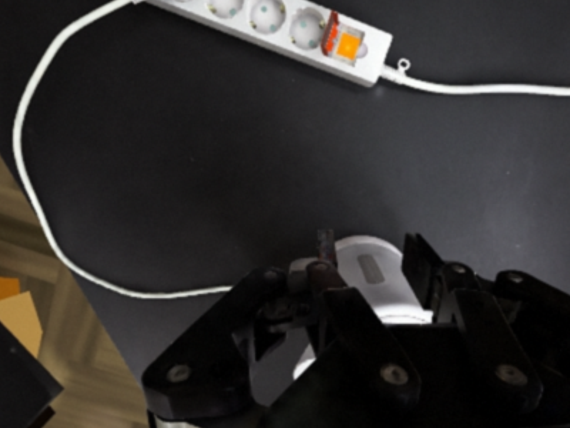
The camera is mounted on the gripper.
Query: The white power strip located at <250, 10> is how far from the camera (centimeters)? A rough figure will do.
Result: 36cm
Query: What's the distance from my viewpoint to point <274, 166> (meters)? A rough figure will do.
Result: 0.42m
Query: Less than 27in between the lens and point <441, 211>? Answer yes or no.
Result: Yes
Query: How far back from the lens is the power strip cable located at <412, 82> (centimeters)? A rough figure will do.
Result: 36cm
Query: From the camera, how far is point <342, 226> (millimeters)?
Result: 426mm
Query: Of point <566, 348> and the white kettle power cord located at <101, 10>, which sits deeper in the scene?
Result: The white kettle power cord located at <101, 10>
